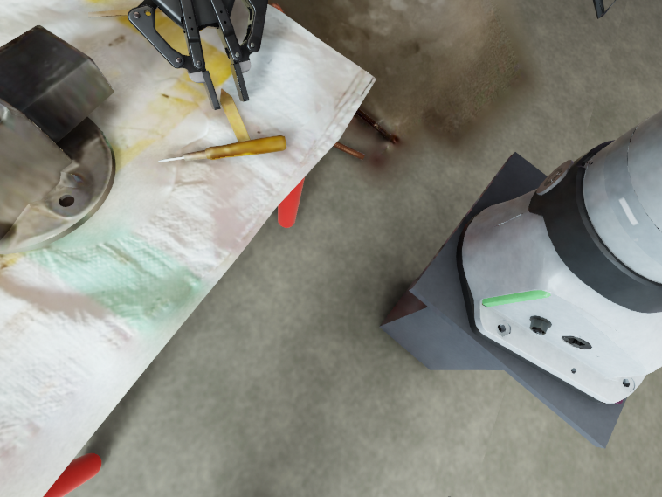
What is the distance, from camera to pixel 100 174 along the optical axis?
0.36 meters

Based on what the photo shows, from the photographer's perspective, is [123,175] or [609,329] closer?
[609,329]

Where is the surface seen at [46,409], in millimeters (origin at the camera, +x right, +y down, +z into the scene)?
(-233, 132, 299)

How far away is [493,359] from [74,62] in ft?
1.56

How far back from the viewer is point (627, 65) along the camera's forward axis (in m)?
1.14

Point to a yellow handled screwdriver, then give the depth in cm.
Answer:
[279,143], 39.4 cm

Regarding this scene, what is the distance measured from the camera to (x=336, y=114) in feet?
1.43

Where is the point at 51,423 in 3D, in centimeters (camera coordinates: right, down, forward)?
(-22.7, 14.2, 29.7)

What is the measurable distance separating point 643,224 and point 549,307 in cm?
11.0

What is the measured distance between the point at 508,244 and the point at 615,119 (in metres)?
1.06

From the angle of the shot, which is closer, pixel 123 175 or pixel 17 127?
pixel 17 127

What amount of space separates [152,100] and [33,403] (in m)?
0.31

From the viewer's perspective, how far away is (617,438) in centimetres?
78.9

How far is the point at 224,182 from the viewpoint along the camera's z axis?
0.39 meters

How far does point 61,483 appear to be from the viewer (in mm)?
465

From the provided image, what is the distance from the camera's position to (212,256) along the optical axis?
0.36m

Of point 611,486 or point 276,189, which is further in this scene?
point 611,486

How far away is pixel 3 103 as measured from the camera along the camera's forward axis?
274mm
